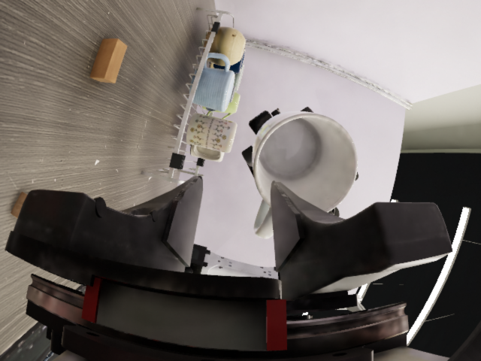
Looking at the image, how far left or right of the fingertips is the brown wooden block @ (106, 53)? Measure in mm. Looks like 154 mm to the left.
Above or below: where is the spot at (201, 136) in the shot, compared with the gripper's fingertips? The spot at (201, 136) appears above the gripper's fingertips in the shot.
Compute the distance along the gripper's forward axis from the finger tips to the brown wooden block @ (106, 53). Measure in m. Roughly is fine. I'd say 0.13 m.
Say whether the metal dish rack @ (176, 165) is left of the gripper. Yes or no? Yes.
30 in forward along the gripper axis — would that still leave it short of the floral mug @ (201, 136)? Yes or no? No.
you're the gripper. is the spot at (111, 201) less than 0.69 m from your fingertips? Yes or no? Yes.
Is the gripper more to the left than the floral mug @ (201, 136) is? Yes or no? No.
